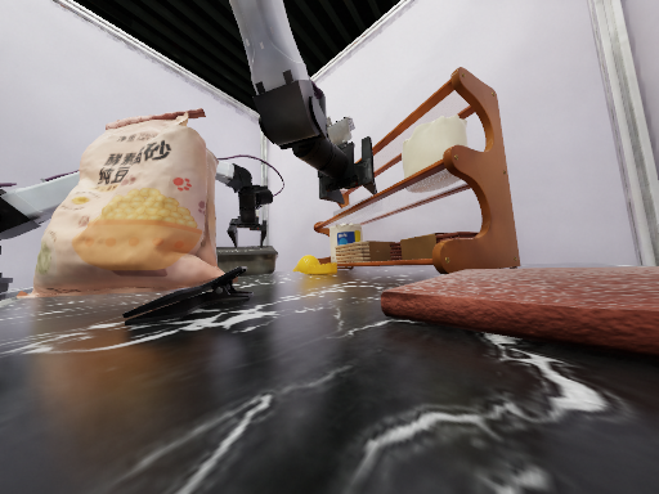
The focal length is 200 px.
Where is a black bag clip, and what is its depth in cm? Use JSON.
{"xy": [218, 287], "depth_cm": 12.6}
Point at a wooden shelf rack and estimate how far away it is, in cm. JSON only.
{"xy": [474, 94], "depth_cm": 29.9}
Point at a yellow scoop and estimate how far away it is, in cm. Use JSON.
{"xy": [309, 268], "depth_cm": 47.1}
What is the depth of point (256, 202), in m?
0.74
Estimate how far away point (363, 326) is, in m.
0.07
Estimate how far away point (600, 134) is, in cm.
42.2
